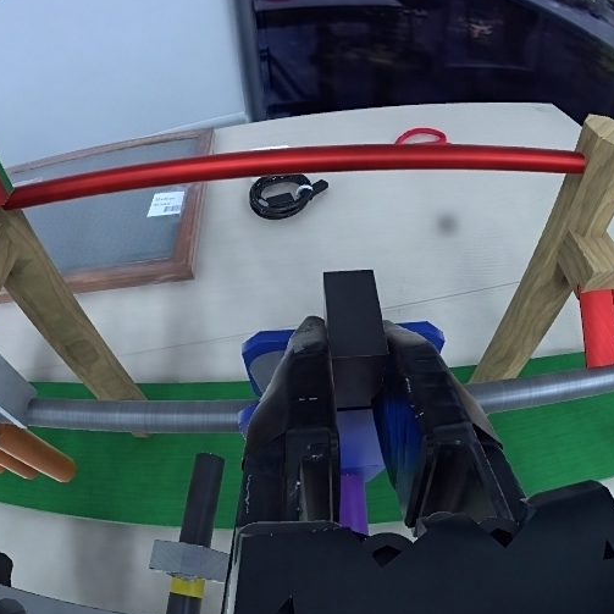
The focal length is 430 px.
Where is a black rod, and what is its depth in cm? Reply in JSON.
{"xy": [184, 570], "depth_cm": 10.4}
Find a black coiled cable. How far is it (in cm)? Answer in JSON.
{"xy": [263, 206], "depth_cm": 41.3}
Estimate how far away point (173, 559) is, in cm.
10.7
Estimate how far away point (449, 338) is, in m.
0.324
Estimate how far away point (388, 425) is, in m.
0.089
